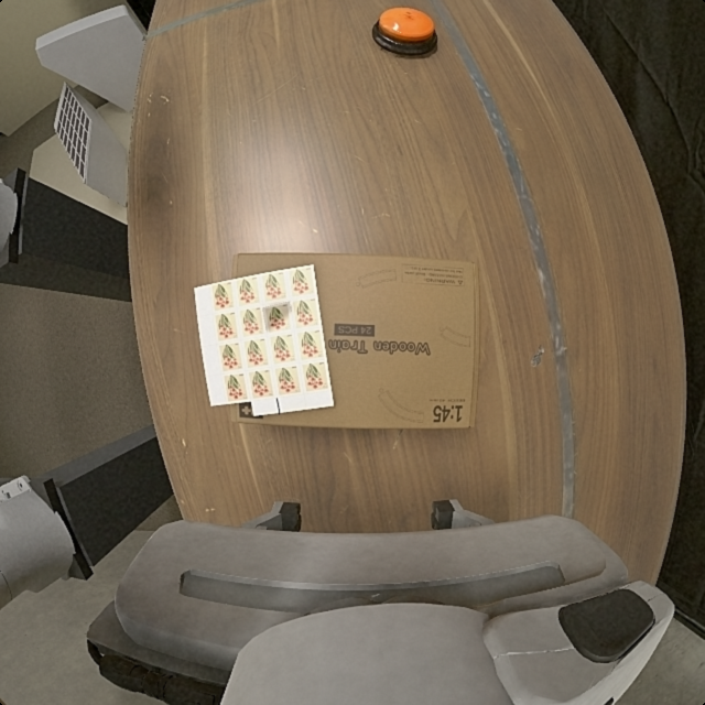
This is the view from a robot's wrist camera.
Checking: how far is the loose postage stamp at pixel <275, 316> from my camera right now, in millimetres?
258 mm.

The cardboard packing box at pixel <398, 378> — depth, in millimetres?
269 mm.

So how far away from us is point <449, 270> in this picture, in millimetres?
267 mm.

